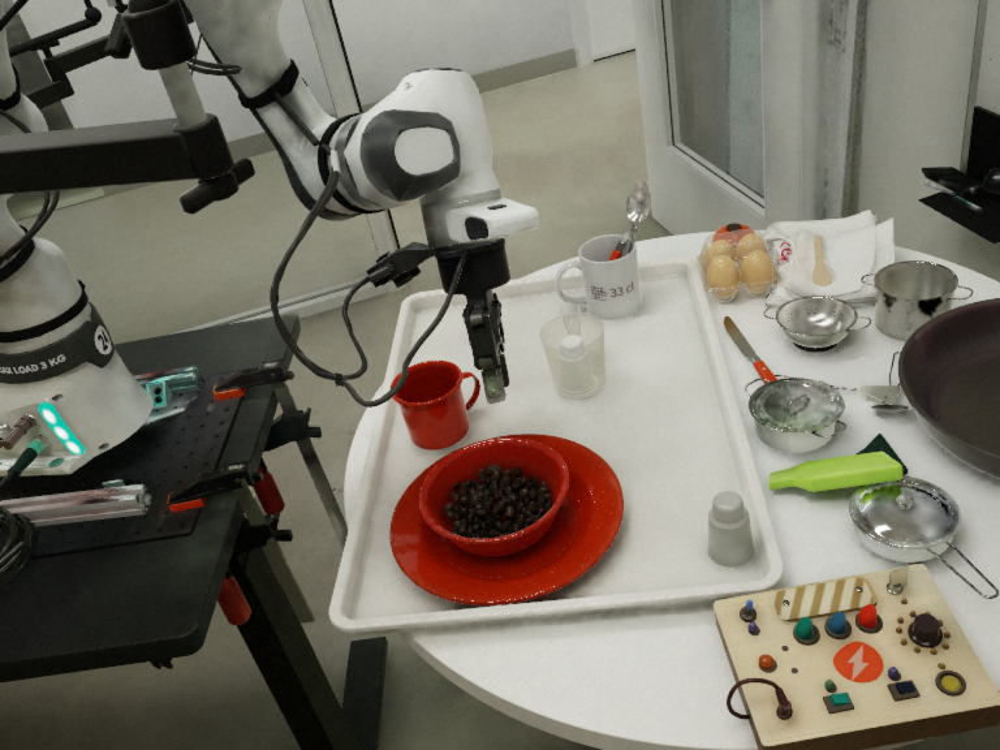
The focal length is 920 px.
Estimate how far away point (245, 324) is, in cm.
135.2
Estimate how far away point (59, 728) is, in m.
1.823
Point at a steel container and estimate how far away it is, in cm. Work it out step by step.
Pixel: (930, 284)
Opposite edges: (875, 315), (945, 267)
Size in the image = √((945 - 875)² + (315 - 267)²) = 85 px
Actual size ≈ 10.3 cm
Depth = focal length · actual size / size in the image = 920 · 10.3 / 85 = 111.5 cm
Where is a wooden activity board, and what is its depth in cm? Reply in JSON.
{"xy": [847, 682], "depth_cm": 75.7}
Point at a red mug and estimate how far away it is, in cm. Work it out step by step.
Pixel: (426, 405)
Opposite edges: (414, 444), (455, 366)
Size in the image = √((455 - 414)² + (444 - 366)²) = 88 px
Actual size ≈ 11.1 cm
Depth = focal length · actual size / size in the image = 920 · 11.1 / 88 = 116.0 cm
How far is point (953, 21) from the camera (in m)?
1.694
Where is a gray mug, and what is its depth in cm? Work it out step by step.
Pixel: (610, 283)
Opposite edges: (554, 283), (639, 274)
Size in the image = √((639 - 554)² + (283 - 274)²) = 85 px
Actual size ≈ 12.0 cm
Depth = focal length · actual size / size in the image = 920 · 12.0 / 85 = 129.9 cm
